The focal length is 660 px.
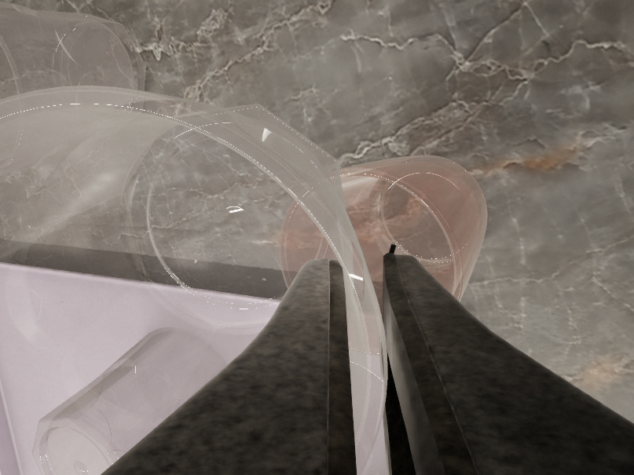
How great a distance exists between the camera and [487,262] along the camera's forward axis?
0.305 metres

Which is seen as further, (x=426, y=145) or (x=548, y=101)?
(x=426, y=145)

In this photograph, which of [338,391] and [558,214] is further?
[558,214]

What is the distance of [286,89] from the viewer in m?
0.327

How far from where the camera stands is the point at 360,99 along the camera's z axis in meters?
0.311

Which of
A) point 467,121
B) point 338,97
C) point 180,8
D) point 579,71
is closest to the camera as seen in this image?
point 579,71

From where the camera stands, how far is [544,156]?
280 mm

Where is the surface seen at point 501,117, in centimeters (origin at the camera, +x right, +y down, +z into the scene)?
(7.9, -5.2, 28.3)

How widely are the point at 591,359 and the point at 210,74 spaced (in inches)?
9.17

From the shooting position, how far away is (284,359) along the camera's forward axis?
0.222 ft

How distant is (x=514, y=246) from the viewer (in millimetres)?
297

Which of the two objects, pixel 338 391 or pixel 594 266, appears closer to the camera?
pixel 338 391

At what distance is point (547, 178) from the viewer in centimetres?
28.2

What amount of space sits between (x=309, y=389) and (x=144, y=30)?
0.334 meters

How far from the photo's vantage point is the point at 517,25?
0.886ft

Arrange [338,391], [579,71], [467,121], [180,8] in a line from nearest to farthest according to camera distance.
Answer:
[338,391] < [579,71] < [467,121] < [180,8]

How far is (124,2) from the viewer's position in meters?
0.357

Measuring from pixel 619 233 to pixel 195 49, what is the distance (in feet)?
0.735

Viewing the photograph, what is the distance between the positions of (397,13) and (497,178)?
0.085 metres

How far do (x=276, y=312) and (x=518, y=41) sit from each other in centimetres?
22.7

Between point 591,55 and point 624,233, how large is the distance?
0.244 feet

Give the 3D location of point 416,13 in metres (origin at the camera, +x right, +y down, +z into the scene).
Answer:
(0.043, -0.097, 0.287)

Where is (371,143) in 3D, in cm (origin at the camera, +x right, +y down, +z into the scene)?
(2.6, -4.5, 31.4)
